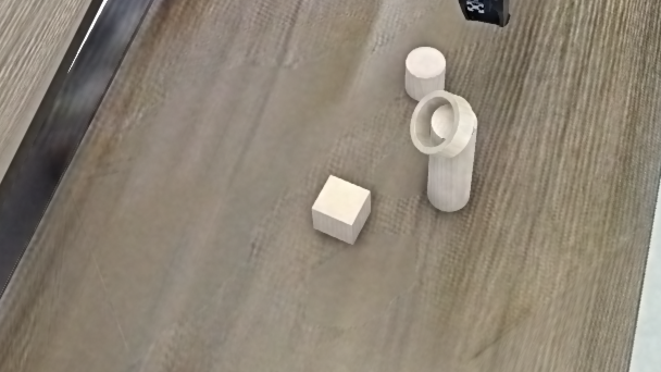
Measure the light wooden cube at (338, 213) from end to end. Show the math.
Physical size ~ 3.9 cm
Edges: (330, 234), (352, 183)
Apparent size = sqrt((352 - 330)**2 + (234 - 183)**2) = 56 px
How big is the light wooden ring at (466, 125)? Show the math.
Physical size ~ 4.1 cm
Edges: (431, 155), (452, 93)
Apparent size = sqrt((452 - 431)**2 + (155 - 93)**2) = 65 px
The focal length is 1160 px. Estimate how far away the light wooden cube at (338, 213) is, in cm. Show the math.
Depth = focal length * physical size / apparent size = 1160 * 3.9 / 56 = 80.8 cm
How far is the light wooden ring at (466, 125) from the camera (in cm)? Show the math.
Depth = focal length * physical size / apparent size = 1160 * 4.1 / 65 = 73.2 cm
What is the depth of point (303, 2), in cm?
92.0
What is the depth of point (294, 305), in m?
0.768
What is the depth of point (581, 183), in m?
0.809
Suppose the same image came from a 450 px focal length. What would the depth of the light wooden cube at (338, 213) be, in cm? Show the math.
Depth = focal length * physical size / apparent size = 450 * 3.9 / 56 = 31.3 cm
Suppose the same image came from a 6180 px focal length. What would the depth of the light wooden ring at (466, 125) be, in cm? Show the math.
Depth = focal length * physical size / apparent size = 6180 * 4.1 / 65 = 389.8 cm
